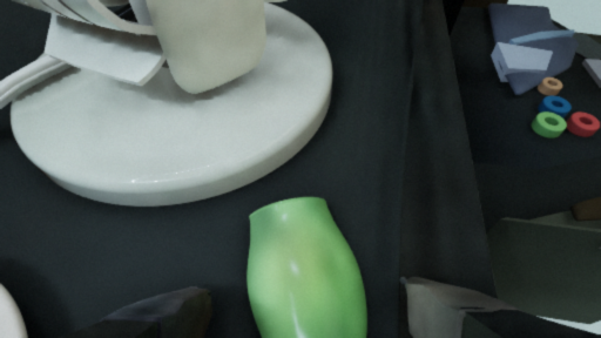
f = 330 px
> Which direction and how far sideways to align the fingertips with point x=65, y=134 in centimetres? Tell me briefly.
Just about 8.9 centimetres to the left.
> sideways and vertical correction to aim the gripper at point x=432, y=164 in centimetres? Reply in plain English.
5.1 centimetres to the right and 2.4 centimetres up, then it's aligned.
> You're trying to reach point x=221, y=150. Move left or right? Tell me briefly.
Left, that's it.
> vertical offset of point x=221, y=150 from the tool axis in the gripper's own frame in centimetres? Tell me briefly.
Estimate: 3.3 centimetres up.
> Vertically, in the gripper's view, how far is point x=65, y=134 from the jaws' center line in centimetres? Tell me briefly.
Around 3.7 centimetres up, I think.
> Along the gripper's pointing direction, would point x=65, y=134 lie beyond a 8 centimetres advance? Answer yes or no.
no
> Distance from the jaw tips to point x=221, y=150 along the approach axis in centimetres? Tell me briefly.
3.1 centimetres in the pointing direction.
